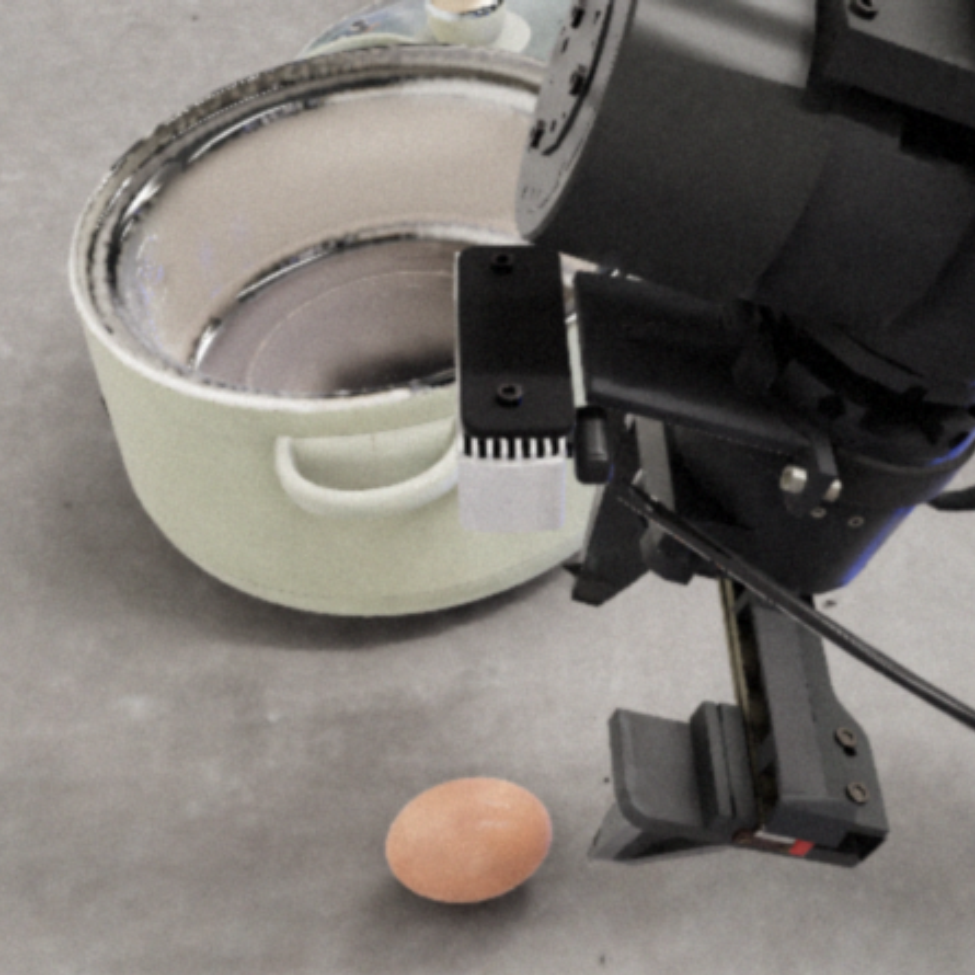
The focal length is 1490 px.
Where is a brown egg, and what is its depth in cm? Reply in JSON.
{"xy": [498, 820], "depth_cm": 50.7}
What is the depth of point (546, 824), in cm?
51.7
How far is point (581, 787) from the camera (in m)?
0.556
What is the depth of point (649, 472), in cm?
34.3
